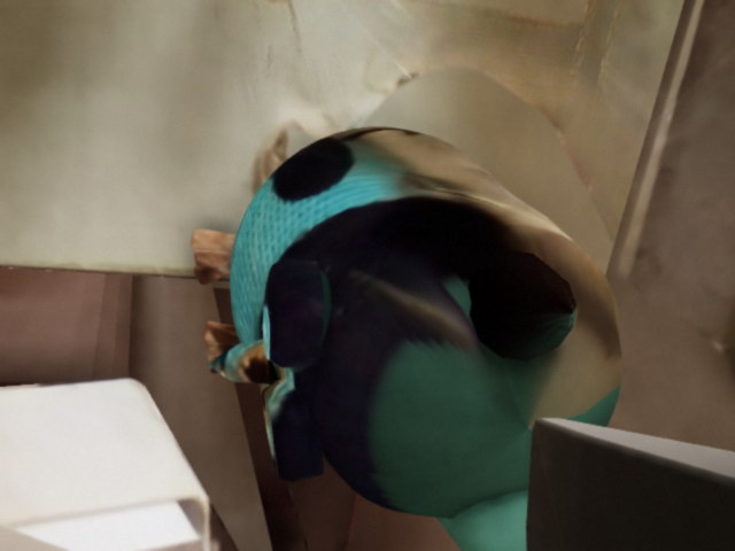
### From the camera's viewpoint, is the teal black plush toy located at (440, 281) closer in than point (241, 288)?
Yes

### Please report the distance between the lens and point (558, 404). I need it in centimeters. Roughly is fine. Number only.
19

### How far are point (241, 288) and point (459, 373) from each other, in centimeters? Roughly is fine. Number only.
10

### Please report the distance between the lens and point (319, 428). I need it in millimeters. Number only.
204

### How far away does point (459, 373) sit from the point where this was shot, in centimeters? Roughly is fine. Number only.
18

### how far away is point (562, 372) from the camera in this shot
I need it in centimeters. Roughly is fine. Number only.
19

